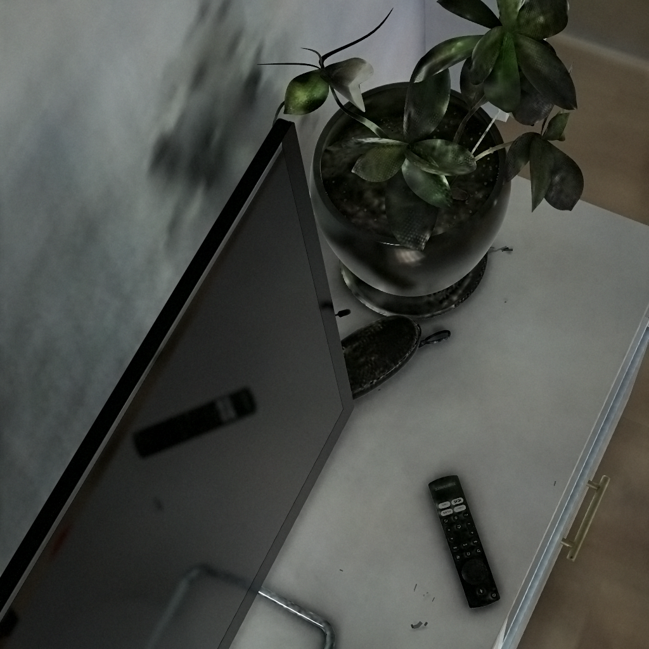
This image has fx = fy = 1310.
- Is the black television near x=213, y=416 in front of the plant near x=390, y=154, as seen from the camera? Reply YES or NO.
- YES
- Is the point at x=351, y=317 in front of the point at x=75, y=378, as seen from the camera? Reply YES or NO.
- NO
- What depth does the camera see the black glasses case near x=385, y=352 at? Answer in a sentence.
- The camera is 1.57 metres from the black glasses case near x=385, y=352.
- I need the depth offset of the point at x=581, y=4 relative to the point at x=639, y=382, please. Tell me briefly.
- 0.35 metres behind.
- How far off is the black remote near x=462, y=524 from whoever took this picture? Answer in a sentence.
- It's 1.51 metres away.
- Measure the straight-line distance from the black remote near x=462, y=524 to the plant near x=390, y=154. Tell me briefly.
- 0.45 metres or so.
